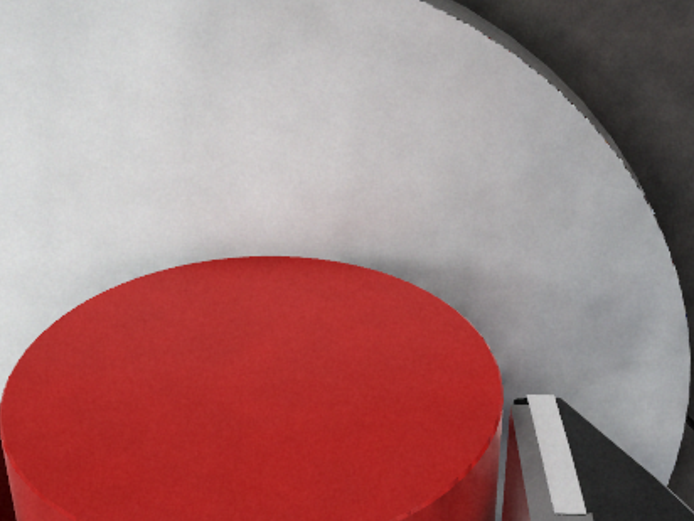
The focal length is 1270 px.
I want to know how far the surface at <349, 142> is from the camera. Use m. 0.144 m
Estimate depth: the surface at <194, 102>. Use m. 0.142 m
camera to the surface at <529, 63> distance pls
Use m. 0.141 m
What's the depth of the surface at <418, 329> in this frame? Use m. 0.138 m
depth of the surface at <374, 115>
Use m. 0.143 m
Estimate the camera's range to the surface at <521, 418>. Use m. 0.134 m
